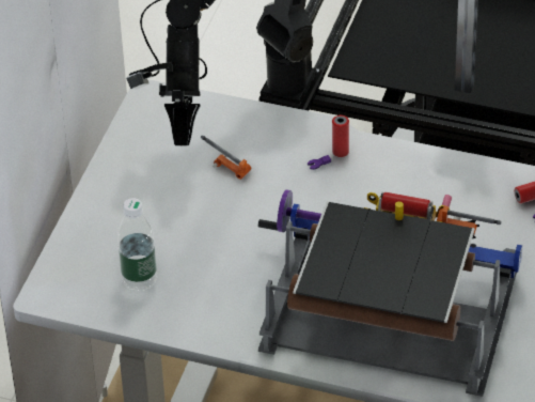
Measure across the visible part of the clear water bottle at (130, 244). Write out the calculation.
True span ≈ 5.8 cm
Edge pixels: (118, 246), (153, 242)
Apparent span = √((153 - 118)² + (246 - 242)²) = 35 px
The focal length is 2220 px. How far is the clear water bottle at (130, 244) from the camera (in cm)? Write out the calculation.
Depth = focal length × true span / apparent span = 2220 × 5.8 / 35 = 367.9 cm
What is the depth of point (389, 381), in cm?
352.4
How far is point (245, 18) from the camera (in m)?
5.354
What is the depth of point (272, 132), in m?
3.961
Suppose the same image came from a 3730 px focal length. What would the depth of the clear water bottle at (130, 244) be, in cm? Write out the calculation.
Depth = focal length × true span / apparent span = 3730 × 5.8 / 35 = 618.1 cm
